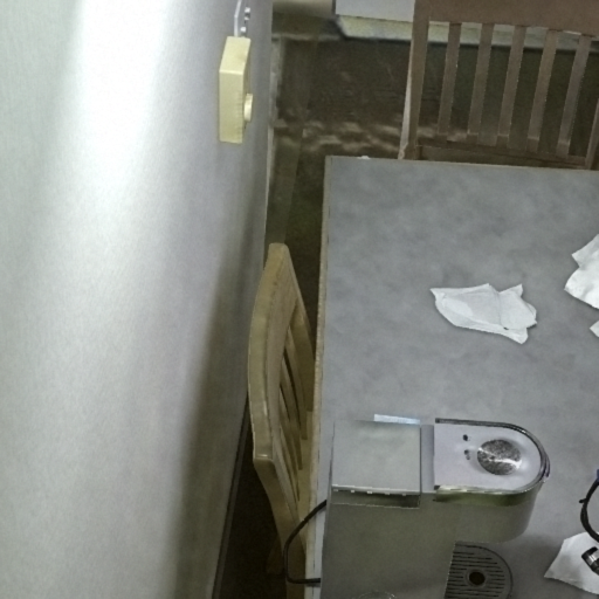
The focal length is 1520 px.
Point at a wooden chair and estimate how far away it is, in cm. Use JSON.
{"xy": [586, 15], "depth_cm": 288.2}
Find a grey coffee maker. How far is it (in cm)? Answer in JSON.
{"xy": [446, 493], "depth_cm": 184.3}
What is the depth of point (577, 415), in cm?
231.7
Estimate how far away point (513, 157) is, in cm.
307.4
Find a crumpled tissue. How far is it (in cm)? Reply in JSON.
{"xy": [508, 312], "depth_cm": 244.5}
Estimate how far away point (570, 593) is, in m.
2.101
